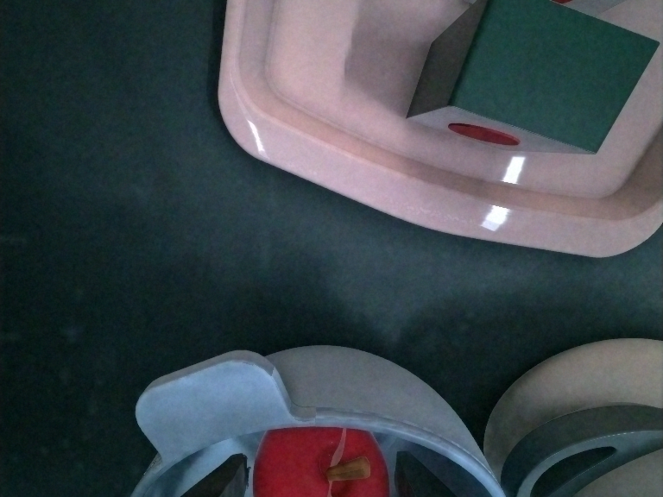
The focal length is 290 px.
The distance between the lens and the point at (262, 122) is 84 millimeters.
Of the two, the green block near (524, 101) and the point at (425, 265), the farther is the point at (425, 265).
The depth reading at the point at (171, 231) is 109 millimeters.
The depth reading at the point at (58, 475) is 156 millimeters.
